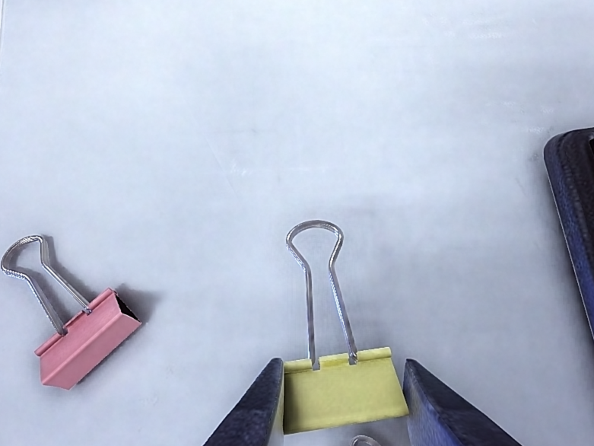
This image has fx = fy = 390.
1. Of the pink clip at (106, 320) and the yellow clip at (380, 394), which is a longer way from the camera?
the pink clip
2. How far into the scene is the surface at (245, 87), counting from the camera?
14.7 cm
3. Depth estimate for the surface at (398, 226), please.
13.4 cm
4. Which of these two is further from the camera: the surface at (252, 27), the surface at (468, 360)?
the surface at (252, 27)
